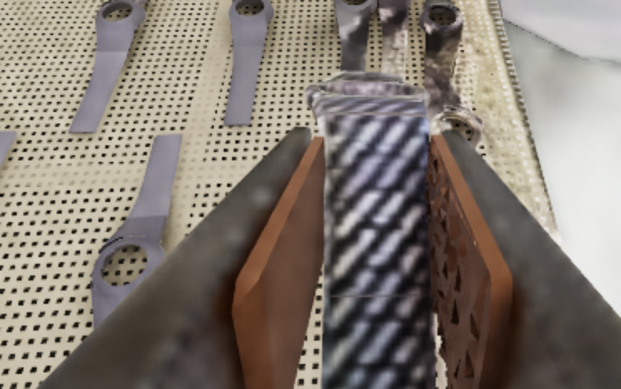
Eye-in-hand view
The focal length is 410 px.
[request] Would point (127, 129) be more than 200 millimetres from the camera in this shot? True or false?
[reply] true
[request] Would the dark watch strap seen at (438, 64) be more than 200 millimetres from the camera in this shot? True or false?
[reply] true
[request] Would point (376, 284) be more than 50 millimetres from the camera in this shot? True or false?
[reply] true
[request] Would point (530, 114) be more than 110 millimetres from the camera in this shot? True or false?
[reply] true
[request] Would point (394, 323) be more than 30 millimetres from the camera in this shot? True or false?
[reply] true
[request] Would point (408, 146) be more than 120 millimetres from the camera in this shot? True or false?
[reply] false
